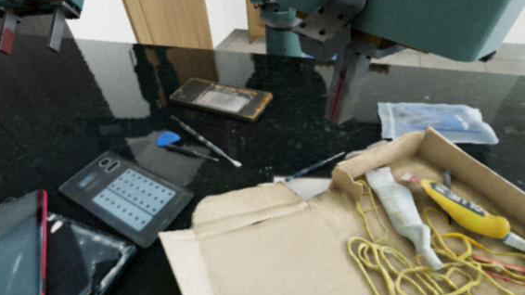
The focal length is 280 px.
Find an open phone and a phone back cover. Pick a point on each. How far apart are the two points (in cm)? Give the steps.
Open phone: at (254, 108), depth ≈ 41.4 cm
Phone back cover: at (143, 195), depth ≈ 31.9 cm
Difference in the image plane ≈ 17.3 cm
Depth difference = 41.4 − 31.9 = 9.5 cm
Total distance = √(difference in the image plane² + depth difference²) = √(17.3² + 9.5²) = 19.7 cm
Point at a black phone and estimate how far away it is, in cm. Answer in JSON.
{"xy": [83, 276], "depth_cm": 24.6}
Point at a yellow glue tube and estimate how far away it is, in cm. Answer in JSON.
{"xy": [477, 223], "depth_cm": 23.5}
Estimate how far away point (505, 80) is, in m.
0.416
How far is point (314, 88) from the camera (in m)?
0.450
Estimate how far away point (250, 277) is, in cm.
21.1
